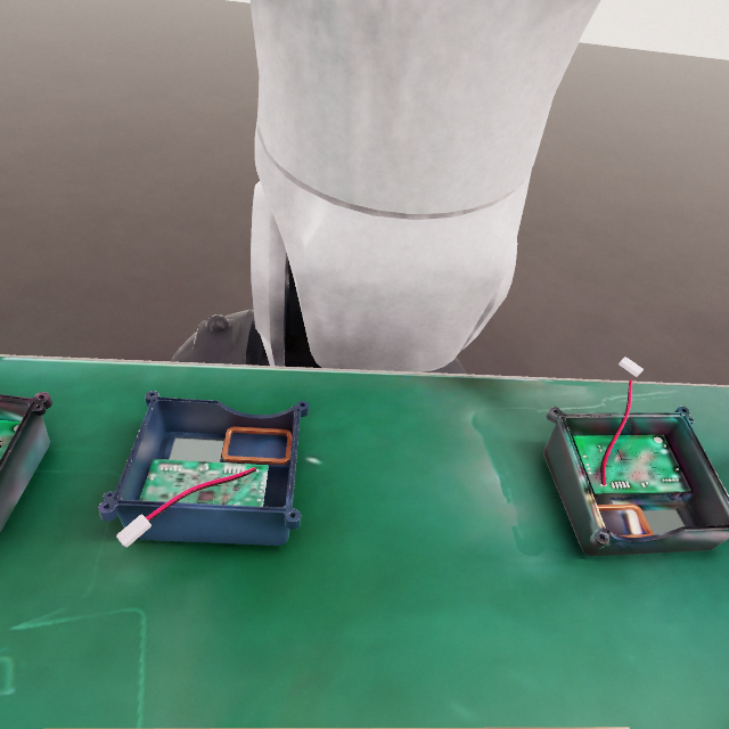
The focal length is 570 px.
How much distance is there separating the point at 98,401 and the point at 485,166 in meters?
0.30

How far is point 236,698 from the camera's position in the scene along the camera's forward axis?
0.868 ft

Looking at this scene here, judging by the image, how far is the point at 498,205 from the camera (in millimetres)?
416

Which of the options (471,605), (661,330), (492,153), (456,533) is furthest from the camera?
(661,330)

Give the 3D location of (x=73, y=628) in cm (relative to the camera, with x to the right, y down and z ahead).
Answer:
(-14.2, 12.9, 27.8)

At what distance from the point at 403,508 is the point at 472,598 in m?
0.06

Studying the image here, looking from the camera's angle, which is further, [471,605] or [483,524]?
[483,524]

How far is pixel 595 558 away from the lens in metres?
0.34

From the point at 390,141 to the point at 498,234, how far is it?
11.9cm

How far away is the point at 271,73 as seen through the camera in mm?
368

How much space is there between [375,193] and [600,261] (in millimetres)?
1975

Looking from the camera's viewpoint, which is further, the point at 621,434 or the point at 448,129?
the point at 621,434

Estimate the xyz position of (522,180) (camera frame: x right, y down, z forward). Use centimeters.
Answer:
(11.8, -13.8, 42.5)

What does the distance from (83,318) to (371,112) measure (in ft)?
4.83

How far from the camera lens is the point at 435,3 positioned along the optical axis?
0.30 meters

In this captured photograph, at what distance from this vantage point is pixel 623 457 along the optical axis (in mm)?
370

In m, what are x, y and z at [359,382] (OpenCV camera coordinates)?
(-0.004, 0.013, 0.420)

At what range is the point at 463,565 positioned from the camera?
325 millimetres

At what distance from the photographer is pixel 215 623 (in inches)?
11.30

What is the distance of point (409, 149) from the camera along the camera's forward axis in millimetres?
356

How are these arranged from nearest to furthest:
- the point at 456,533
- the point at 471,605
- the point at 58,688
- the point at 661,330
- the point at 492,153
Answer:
the point at 58,688, the point at 471,605, the point at 456,533, the point at 492,153, the point at 661,330

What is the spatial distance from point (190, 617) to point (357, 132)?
293mm

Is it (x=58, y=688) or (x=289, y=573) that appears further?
(x=289, y=573)
